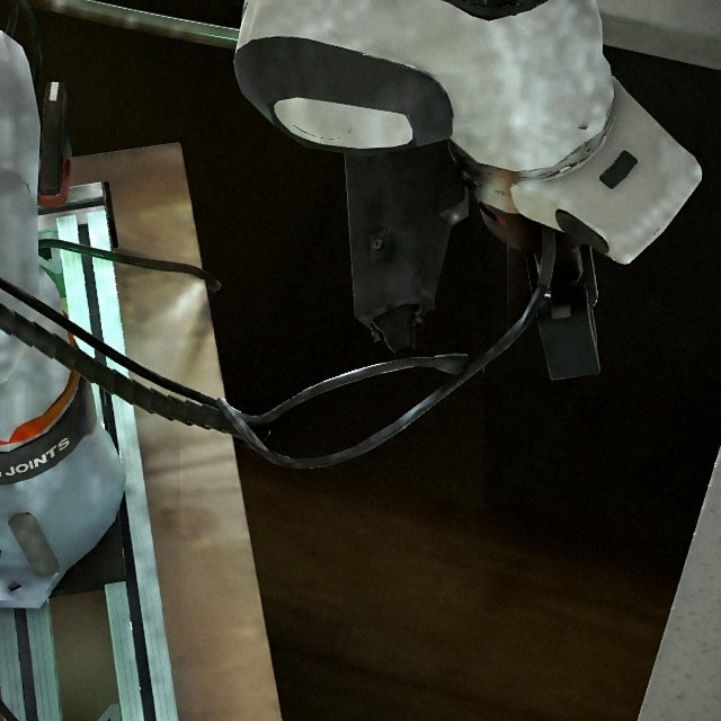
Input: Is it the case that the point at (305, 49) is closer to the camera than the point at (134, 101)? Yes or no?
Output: yes
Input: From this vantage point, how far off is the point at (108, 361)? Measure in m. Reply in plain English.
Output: Approximately 2.01 m.
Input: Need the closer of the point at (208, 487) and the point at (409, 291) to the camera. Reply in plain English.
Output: The point at (409, 291) is in front.
